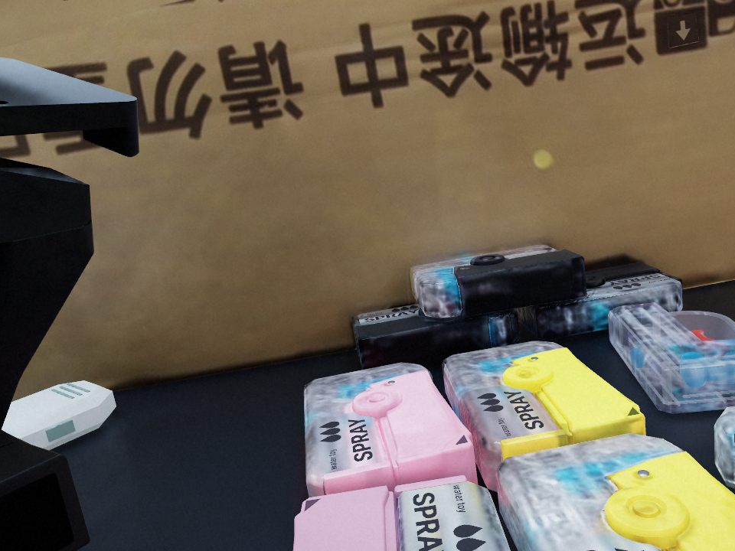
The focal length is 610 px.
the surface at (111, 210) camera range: 13.8 in.
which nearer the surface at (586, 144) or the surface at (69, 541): The surface at (69, 541).
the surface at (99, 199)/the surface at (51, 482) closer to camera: The surface at (51, 482).
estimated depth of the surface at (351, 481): 7.8 in.
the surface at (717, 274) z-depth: 15.5 in.
